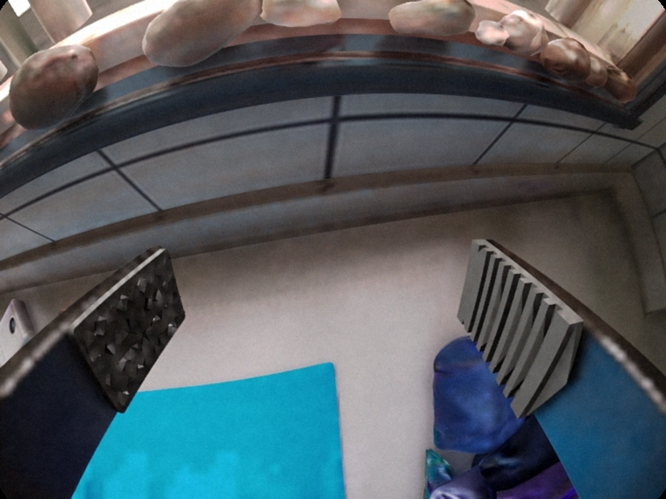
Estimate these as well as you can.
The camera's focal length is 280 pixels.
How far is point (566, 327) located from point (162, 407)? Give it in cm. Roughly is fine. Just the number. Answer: 32
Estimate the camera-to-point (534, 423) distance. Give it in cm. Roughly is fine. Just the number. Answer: 16
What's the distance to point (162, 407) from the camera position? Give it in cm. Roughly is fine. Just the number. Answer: 22
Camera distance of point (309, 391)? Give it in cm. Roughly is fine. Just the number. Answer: 24
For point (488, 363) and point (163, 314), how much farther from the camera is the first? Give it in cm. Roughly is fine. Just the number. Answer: 12
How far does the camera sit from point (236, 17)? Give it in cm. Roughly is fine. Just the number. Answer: 8
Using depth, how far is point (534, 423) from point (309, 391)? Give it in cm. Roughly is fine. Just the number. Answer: 20
